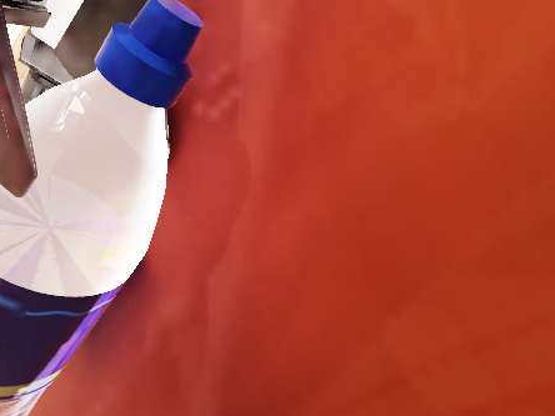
what is distance of the spot at (118, 16) to the camera
Give it in cm. Round it. Tell me briefly.
=> Looks like 26 cm.
what is distance of the spot at (138, 69) to the camera
Give it in cm. Round it. Tell me briefly.
=> Looks like 20 cm.
what is distance of the spot at (4, 289) to the camera
Give it in cm. Round it. Tell me briefly.
=> Looks like 22 cm.
what is distance of the spot at (18, 336) to the camera
Give it in cm. Round it. Tell me briefly.
=> Looks like 23 cm.
what is distance of the spot at (138, 1) to the camera
Give it in cm. Round it. Tell me briefly.
=> Looks like 25 cm.
what is distance of the spot at (16, 126) to the camera
Give it in cm. Round it. Tell me briefly.
=> Looks like 19 cm.
Judging from the image, how far is the spot at (16, 126) from the spot at (4, 289)? Give it in cm. Round it. Answer in a sentence.
=> It comes to 6 cm.
What's the length of the vector from the spot at (65, 0) to the spot at (138, 69)? Give it in cm. Round it. Tell me briefly.
=> 50 cm
